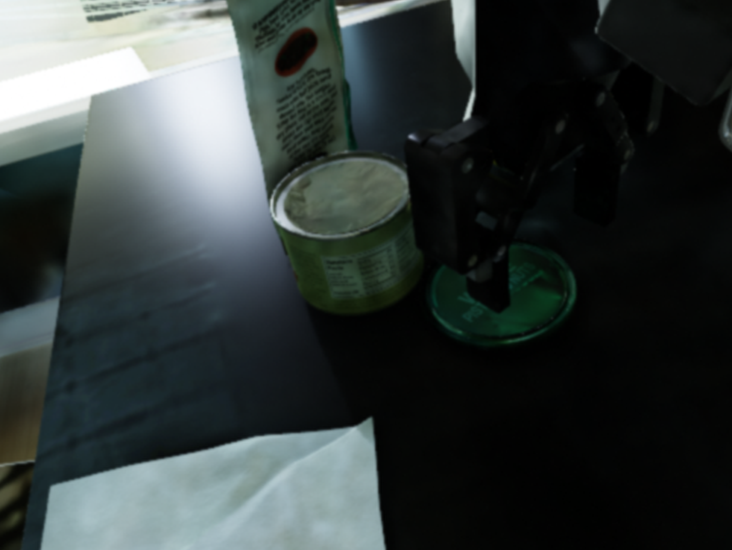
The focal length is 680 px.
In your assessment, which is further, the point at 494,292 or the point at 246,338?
the point at 246,338

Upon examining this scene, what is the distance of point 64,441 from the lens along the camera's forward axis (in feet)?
1.227

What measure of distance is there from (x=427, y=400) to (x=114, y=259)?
267mm

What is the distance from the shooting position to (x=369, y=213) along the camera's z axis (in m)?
0.380

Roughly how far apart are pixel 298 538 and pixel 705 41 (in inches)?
9.77

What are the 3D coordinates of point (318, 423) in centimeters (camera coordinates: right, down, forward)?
(-2.5, 7.7, 35.4)

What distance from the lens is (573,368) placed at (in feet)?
1.157

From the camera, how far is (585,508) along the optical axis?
297mm

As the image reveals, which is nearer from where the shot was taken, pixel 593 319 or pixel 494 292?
pixel 494 292

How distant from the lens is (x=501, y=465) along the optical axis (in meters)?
0.319

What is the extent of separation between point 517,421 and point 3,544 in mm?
573

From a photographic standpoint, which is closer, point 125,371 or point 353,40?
point 125,371

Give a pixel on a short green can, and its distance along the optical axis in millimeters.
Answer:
(359, 256), 376 millimeters

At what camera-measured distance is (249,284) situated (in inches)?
17.52

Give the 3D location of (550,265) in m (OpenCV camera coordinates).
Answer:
(0.110, -0.006, 0.403)

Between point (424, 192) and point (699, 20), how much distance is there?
0.126 m

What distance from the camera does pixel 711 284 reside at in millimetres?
378

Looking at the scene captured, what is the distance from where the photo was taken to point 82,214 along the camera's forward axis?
544mm
